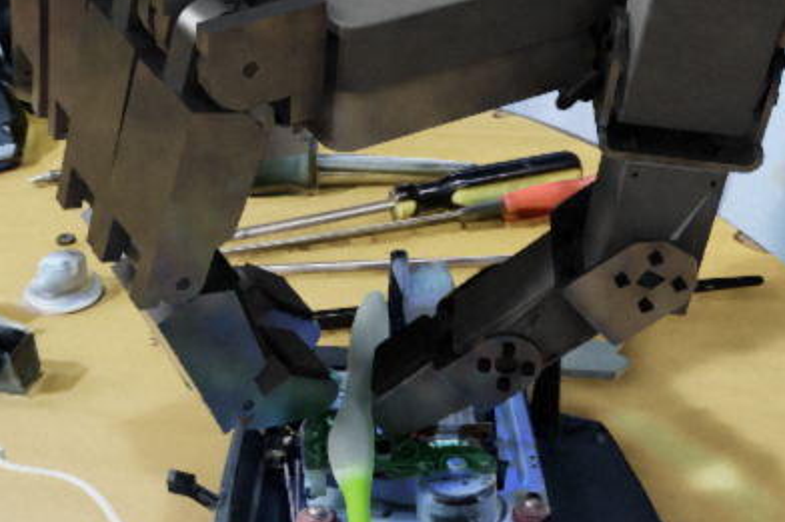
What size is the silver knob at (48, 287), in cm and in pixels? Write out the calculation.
Actual span ≈ 3.0 cm
Edges: (24, 299), (88, 268)
Span in pixels = sqrt((88 - 24)^2 + (299 - 268)^2) = 71 px
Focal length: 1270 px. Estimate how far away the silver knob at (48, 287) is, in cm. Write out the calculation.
Depth = focal length * actual span / span in pixels = 1270 * 3.0 / 71 = 53.7 cm
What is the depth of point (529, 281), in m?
0.336
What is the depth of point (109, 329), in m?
0.518
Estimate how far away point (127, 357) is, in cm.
49.8
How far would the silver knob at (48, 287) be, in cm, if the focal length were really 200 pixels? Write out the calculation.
Depth = focal length * actual span / span in pixels = 200 * 3.0 / 71 = 8.5 cm
